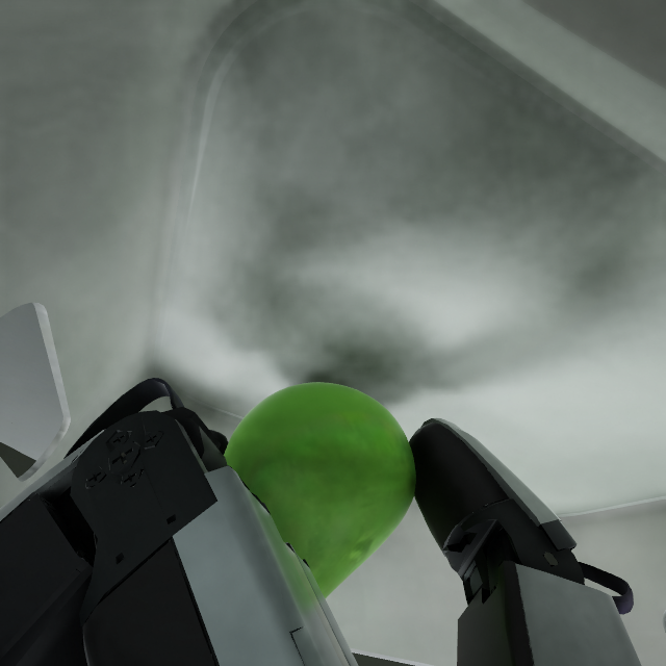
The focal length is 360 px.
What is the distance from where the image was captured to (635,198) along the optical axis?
83 mm

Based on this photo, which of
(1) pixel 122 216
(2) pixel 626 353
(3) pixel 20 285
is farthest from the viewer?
(2) pixel 626 353

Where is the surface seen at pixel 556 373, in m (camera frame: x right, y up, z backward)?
(0.082, -0.015, -0.131)

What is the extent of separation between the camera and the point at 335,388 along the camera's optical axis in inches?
4.92

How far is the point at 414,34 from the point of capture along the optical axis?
0.07 m

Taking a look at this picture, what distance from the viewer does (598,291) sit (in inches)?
4.04

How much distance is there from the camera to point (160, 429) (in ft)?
0.17

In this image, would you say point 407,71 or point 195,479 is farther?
point 407,71

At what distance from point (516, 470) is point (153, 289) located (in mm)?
200

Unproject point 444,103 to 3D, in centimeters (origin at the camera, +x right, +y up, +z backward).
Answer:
(2.3, 4.8, -7.5)

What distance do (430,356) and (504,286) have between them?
4.0 cm

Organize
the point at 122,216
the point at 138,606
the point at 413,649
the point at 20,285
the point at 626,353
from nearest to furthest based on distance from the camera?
the point at 138,606 → the point at 20,285 → the point at 122,216 → the point at 626,353 → the point at 413,649

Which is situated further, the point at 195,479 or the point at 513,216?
the point at 513,216

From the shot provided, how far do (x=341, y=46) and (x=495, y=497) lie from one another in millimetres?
117

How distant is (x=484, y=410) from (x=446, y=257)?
8.5 centimetres

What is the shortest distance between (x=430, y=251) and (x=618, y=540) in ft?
0.72

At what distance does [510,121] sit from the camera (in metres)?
0.07

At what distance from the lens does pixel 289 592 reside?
0.04 metres

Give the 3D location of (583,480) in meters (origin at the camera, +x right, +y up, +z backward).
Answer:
(0.134, -0.079, -0.191)

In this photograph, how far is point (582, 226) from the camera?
8.9 cm

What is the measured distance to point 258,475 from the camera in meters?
0.10

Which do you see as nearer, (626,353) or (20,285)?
(20,285)

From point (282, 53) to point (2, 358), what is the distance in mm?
230
